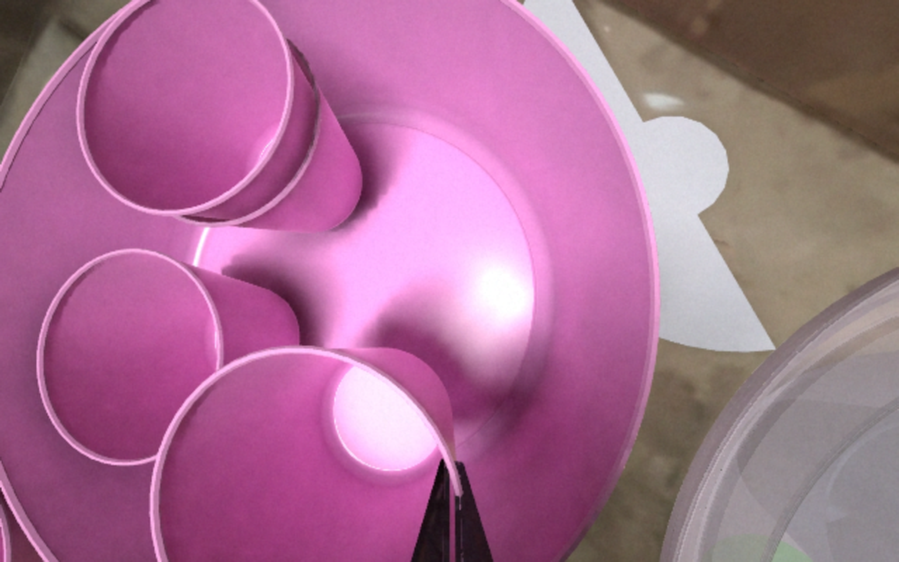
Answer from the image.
Straight-line distance, gripper fingertips to the clear round lid seen at 847,354?
a: 0.06 m
b: 0.13 m
c: 0.03 m
d: 0.26 m
=> b
I want to know the distance between the gripper fingertips and the pink cup seen at 333,170.
a: 0.50 m
b: 0.24 m
c: 0.12 m
d: 1.04 m
=> c
is the clear round container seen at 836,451 more right than the gripper fingers
a: No
b: Yes
=> b
